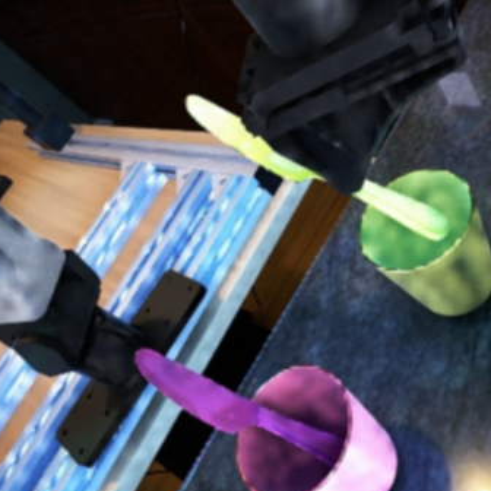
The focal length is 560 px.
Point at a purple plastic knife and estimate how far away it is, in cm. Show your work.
Position in the image: (241, 409)
Edges: (225, 432), (242, 396)
Apparent span = sqrt((242 - 225)^2 + (432 - 396)^2) = 40 px
True span: about 2.2 cm
Depth = focal length * true span / apparent span = 560 * 2.2 / 40 = 30.8 cm
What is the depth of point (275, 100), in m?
0.237
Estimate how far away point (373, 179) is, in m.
0.507
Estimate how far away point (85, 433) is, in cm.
52.9
